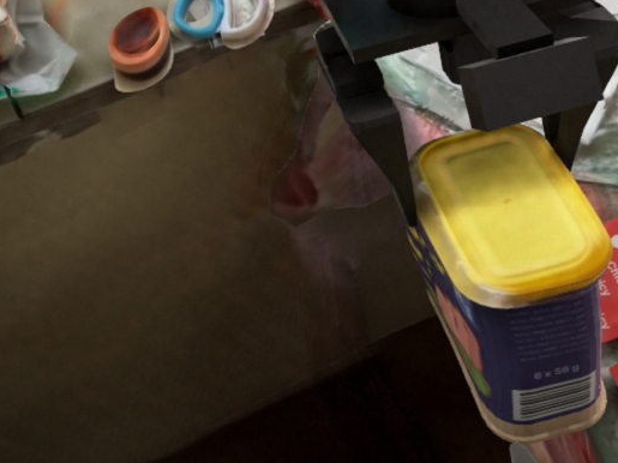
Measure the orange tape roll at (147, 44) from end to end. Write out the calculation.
Physical size: about 4.7 cm
Edges: (135, 10), (146, 88)
Apparent size = sqrt((146 - 135)^2 + (88 - 10)^2) = 79 px
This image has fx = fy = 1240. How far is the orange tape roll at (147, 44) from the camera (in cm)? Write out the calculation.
Distance from the camera = focal length * physical size / apparent size = 1240 * 4.7 / 79 = 73.8 cm
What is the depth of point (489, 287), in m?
0.48
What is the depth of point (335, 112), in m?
0.83
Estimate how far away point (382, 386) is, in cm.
141.9
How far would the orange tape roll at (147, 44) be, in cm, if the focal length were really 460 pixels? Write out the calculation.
Distance from the camera = focal length * physical size / apparent size = 460 * 4.7 / 79 = 27.4 cm
